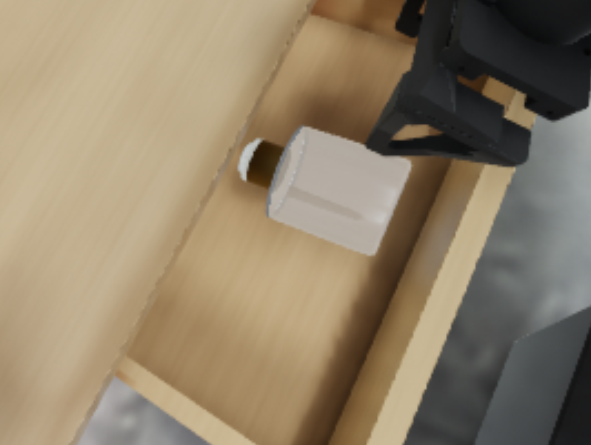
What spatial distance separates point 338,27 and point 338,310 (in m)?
0.235

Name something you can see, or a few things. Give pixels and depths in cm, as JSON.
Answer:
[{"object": "small white bottle", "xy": [352, 196], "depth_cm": 37.3}]

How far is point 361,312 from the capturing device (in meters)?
0.415

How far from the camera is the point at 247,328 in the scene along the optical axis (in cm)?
41.1

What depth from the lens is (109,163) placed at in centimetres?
33.6

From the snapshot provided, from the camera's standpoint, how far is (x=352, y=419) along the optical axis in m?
0.358

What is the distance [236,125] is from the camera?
13.50 inches

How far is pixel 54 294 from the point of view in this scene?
308 millimetres

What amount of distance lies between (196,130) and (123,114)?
0.050 meters

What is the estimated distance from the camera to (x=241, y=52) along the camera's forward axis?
14.19 inches

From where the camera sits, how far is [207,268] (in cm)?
42.6

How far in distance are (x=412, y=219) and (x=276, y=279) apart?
0.103 metres

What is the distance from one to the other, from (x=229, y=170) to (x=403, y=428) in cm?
22.6

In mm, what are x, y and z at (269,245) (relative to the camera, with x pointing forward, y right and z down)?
(431, -23, 16)

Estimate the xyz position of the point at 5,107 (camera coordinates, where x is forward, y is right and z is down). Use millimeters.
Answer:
(352, -197, -79)
